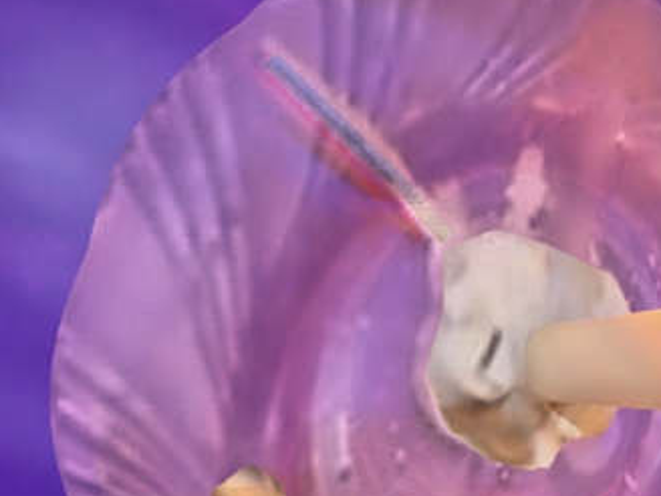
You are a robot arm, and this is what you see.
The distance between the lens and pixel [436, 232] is 126 mm.
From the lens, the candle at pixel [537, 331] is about 121 mm away.
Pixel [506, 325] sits 118 mm from the camera.
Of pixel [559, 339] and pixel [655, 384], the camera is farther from pixel [559, 339].
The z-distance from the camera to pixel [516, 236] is 126 mm.
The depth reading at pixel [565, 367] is 105 mm.
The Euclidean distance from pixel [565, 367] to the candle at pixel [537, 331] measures 17 mm.
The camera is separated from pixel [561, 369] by 107 mm.
